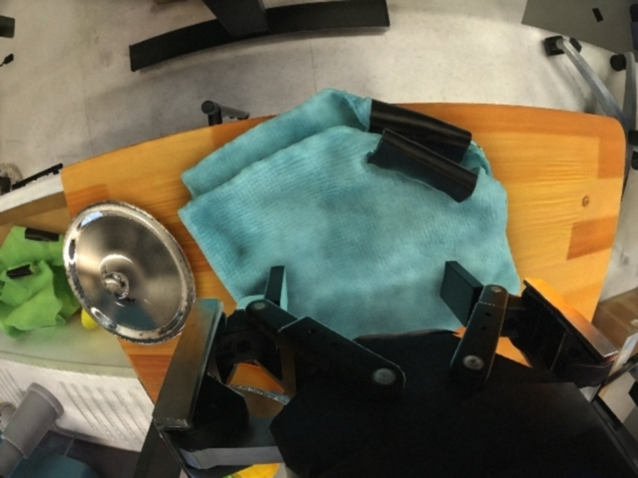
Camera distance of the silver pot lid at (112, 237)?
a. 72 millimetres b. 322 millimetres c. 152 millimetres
c
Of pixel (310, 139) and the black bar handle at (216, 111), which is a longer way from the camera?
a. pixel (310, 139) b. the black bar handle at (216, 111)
b
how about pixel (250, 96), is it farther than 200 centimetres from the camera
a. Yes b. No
b
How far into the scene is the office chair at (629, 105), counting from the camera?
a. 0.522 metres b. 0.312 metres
a
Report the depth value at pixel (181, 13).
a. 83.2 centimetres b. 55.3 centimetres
b
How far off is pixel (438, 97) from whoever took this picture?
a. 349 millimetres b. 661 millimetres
b
